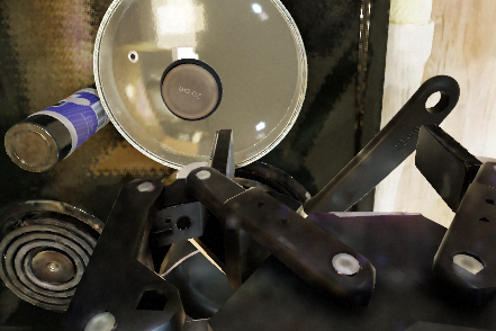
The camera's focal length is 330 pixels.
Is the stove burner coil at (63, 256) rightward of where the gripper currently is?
no
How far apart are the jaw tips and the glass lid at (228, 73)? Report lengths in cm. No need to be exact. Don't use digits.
fifteen centimetres
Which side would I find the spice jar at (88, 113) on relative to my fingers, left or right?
left
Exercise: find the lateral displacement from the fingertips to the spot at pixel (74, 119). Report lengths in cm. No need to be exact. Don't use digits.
nineteen centimetres left
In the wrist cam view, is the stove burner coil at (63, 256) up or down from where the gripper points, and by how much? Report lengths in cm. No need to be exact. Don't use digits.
twenty-five centimetres down
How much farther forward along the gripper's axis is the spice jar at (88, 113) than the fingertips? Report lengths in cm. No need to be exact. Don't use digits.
fourteen centimetres
